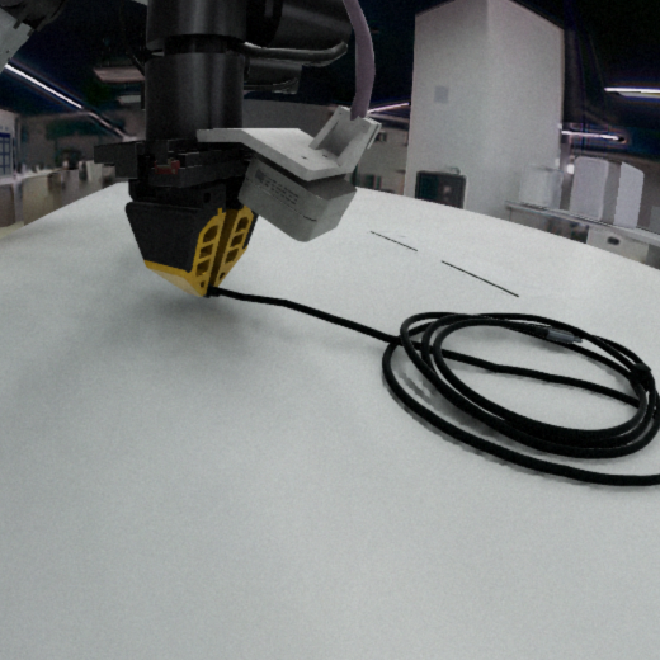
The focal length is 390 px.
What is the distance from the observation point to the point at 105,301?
237 millimetres

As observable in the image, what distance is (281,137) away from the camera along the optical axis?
0.543ft

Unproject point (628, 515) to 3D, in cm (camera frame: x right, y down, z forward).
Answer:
(10.4, 6.6, 9.8)

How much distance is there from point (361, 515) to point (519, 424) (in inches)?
2.88

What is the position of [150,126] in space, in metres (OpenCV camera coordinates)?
(-0.094, -0.107, 0.172)

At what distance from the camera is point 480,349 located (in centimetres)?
21.6

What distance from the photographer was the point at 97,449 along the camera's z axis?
114mm

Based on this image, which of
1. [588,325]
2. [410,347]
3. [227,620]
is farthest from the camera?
[588,325]

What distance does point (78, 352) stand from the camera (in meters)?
0.172

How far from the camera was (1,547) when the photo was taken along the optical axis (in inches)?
2.71

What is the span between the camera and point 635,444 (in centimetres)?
12.6

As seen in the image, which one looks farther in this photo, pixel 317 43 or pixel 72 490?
pixel 317 43

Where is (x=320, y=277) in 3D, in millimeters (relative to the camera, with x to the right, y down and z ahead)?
(-8, -44, 323)

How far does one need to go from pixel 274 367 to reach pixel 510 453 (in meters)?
0.110

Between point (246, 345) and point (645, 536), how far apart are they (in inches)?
7.68

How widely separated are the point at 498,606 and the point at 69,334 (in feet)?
0.753

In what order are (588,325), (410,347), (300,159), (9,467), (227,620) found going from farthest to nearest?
(588,325), (410,347), (300,159), (9,467), (227,620)

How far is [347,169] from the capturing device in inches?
7.10

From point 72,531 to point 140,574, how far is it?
0.025 meters

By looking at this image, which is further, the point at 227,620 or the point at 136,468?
the point at 136,468

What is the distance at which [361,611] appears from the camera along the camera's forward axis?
3.03 inches

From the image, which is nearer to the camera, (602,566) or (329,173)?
(602,566)

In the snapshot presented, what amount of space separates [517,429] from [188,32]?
0.233 m
